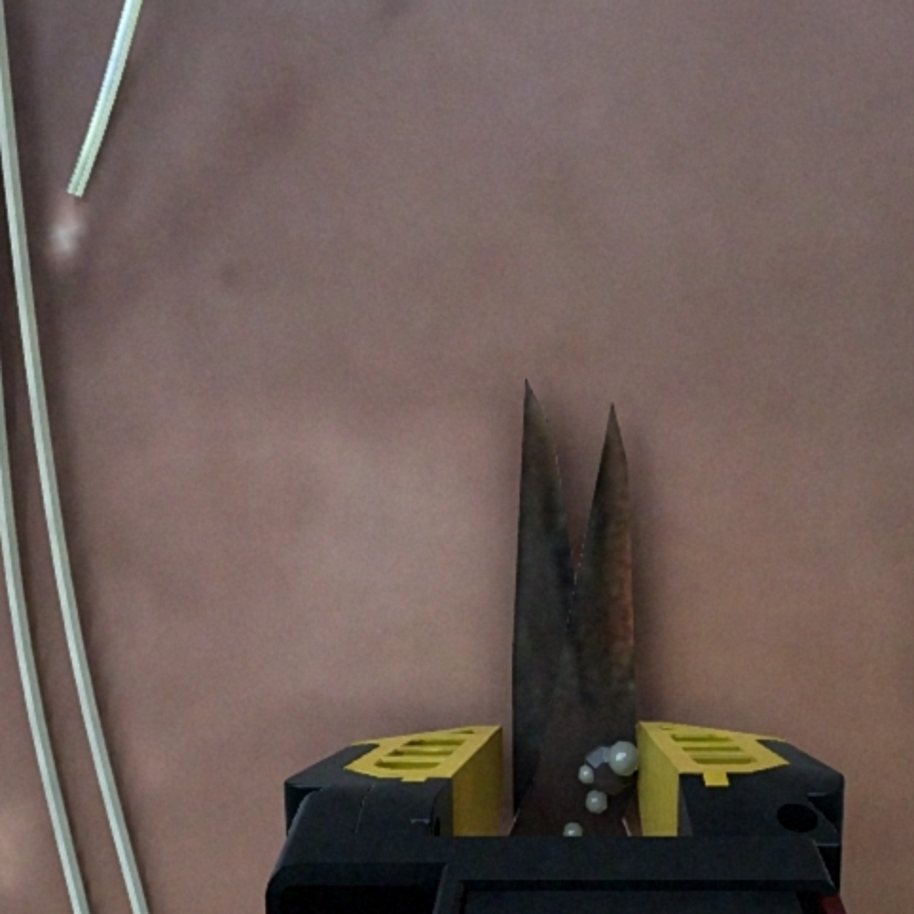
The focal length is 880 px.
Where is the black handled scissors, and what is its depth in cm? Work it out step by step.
Location: (562, 736)
Edges: (513, 607), (633, 611)
Apparent span = √((633 − 513)² + (611 − 607)²) = 120 px
Physical span ≈ 2.6 cm
Distance = focal length × physical span / apparent span = 880 × 2.6 / 120 = 19.1 cm
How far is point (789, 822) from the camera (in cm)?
13.0
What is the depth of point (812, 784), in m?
0.13
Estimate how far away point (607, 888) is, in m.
0.11
